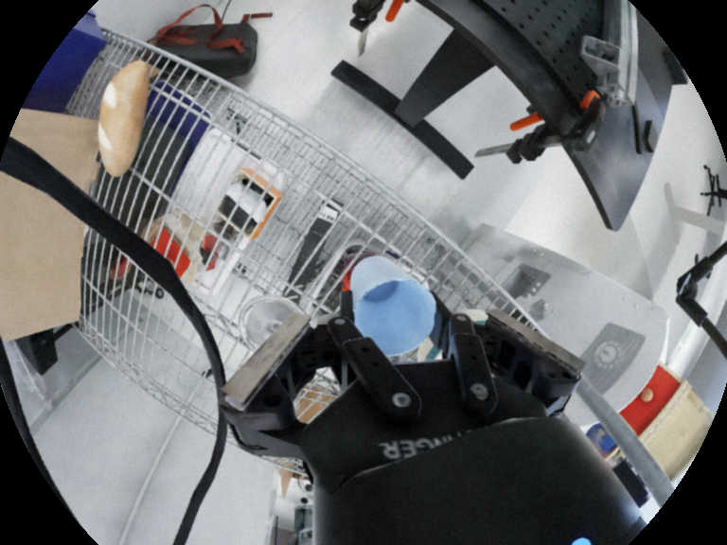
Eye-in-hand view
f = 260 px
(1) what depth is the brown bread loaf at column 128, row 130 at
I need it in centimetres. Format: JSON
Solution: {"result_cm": 17.2}
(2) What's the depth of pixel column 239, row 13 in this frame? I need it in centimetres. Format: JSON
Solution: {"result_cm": 62.5}
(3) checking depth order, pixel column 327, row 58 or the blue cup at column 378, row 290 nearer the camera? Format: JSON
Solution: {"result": "blue cup at column 378, row 290"}
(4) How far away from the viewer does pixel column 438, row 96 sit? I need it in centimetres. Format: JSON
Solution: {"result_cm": 47.0}
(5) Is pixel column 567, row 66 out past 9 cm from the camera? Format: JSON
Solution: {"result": true}
